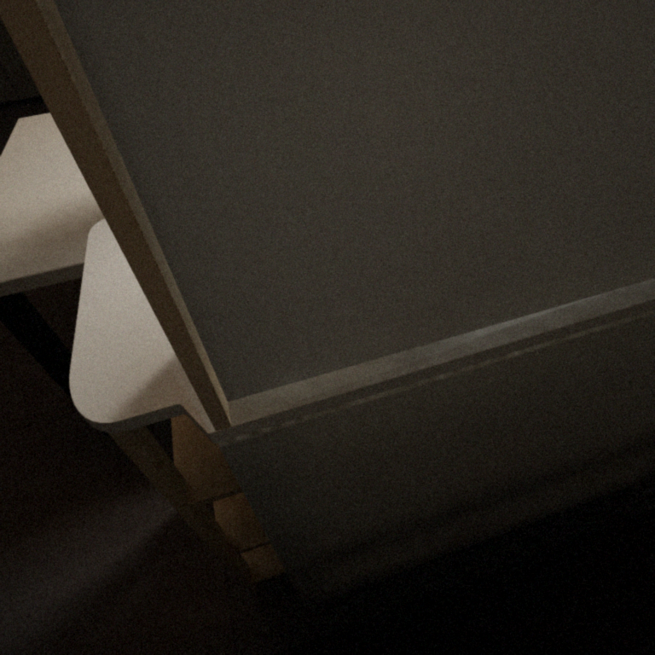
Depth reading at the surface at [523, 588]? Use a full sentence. In this image, the depth of the surface at [523, 588] is roughly 67.1 centimeters.
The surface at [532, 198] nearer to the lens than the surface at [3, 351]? yes
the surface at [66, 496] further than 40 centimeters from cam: yes
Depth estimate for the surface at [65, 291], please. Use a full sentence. The camera's distance to the surface at [65, 291] comes out to 125.1 centimeters.
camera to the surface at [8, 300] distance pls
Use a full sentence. The depth of the surface at [8, 300] is 63.3 centimeters.
